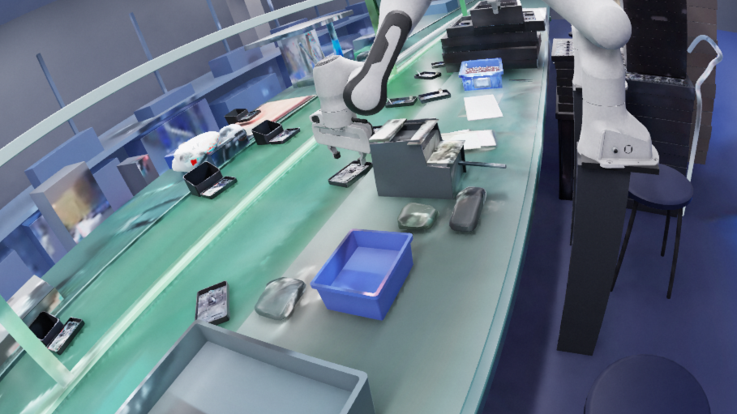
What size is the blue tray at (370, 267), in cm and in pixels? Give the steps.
Real size ≈ 16.9 cm
Edges: (341, 311), (385, 230)
Apparent size = √((385 − 341)² + (311 − 230)²) = 92 px
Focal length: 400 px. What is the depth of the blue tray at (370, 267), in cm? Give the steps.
Depth = focal length × real size / apparent size = 400 × 16.9 / 92 = 73.5 cm
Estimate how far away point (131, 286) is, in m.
1.024
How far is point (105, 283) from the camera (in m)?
1.094
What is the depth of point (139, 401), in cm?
53.8
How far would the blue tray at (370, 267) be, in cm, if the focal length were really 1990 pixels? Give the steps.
Depth = focal length × real size / apparent size = 1990 × 16.9 / 92 = 365.6 cm
